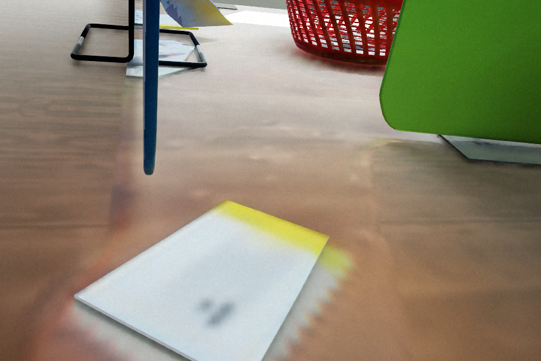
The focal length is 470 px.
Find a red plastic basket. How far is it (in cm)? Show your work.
Location: (355, 57)
Opposite edges: (291, 32), (392, 32)
Size in pixels = 392 - 291 = 101 px
Real size ≈ 10.1 cm
Depth = focal length · real size / size in pixels = 470 · 10.1 / 101 = 47.0 cm
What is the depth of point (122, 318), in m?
0.125
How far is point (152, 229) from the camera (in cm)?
16.8
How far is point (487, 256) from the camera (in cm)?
17.7
